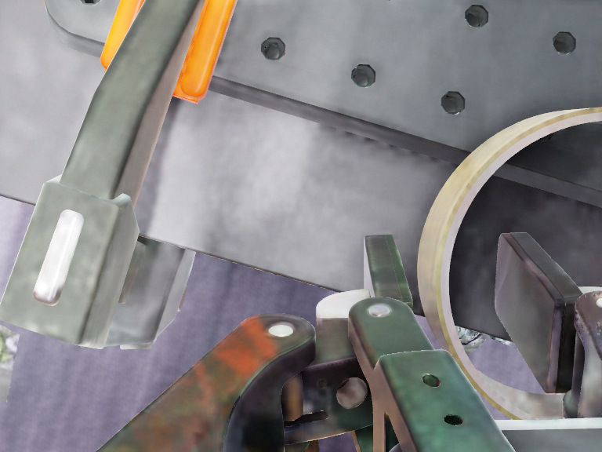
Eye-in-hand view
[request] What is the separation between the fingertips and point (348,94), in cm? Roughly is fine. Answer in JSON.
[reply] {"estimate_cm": 5}
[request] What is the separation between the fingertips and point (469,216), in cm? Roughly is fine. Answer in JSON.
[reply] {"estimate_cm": 3}
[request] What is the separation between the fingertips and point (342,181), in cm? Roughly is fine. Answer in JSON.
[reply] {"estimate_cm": 4}
